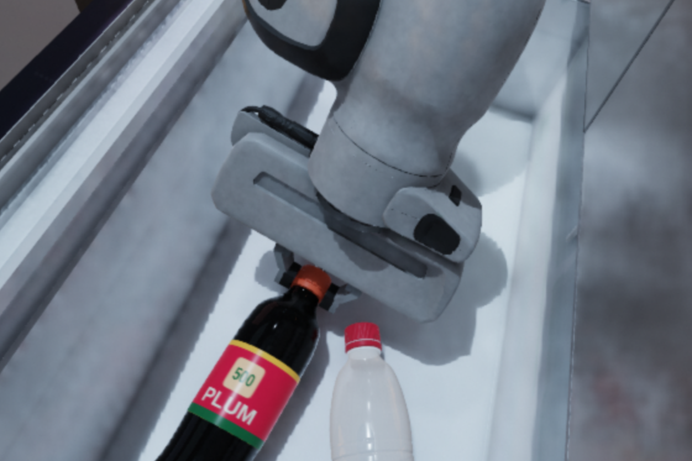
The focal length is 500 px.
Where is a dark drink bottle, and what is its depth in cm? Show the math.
Position in the image: (213, 440)
Edge pixels: (193, 399), (266, 439)
Apparent size = sqrt((266 - 193)^2 + (439 - 399)^2) = 83 px
True size: about 6.1 cm
Depth = focal length * true size / apparent size = 500 * 6.1 / 83 = 36.7 cm
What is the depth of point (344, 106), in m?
0.302
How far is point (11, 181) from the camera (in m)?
0.258
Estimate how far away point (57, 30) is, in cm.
147.2
